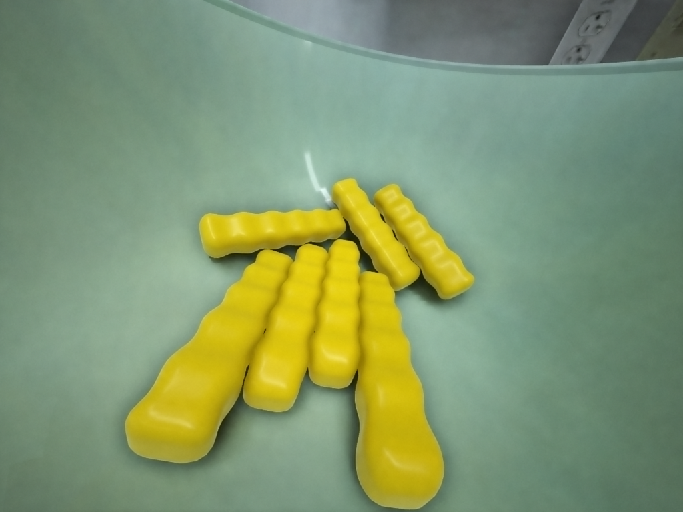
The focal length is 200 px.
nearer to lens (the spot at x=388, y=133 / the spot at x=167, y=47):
the spot at x=167, y=47
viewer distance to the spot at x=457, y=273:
6.6 cm
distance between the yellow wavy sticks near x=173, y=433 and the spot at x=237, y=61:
10.7 cm
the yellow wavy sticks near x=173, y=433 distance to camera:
2.6 cm
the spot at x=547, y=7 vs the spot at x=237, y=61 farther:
the spot at x=547, y=7
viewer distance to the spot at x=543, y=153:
7.1 cm
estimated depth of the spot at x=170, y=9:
6.0 cm
